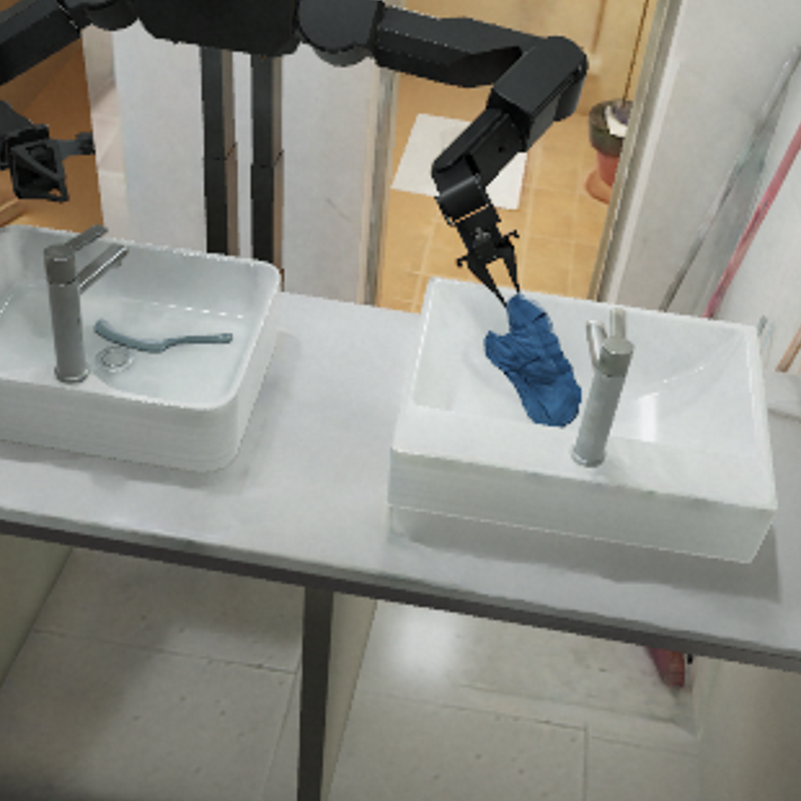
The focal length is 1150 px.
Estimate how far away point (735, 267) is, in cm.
218.6
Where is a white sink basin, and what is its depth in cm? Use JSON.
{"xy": [1, 412], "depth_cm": 168.6}
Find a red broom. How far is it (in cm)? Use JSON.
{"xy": [717, 298], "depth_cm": 223.7}
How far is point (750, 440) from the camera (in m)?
1.673
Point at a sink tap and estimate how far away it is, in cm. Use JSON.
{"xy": [600, 388], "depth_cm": 149.4}
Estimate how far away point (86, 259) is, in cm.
192.3
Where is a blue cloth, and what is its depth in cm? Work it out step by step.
Position in the image: (528, 347)
Endpoints: (509, 324), (574, 418)
Apparent size = √((574 − 509)² + (418 − 324)²) = 114 px
Real size ≈ 17.1 cm
Distance = focal length × real size ÷ apparent size = 1150 × 17.1 ÷ 114 = 172.5 cm
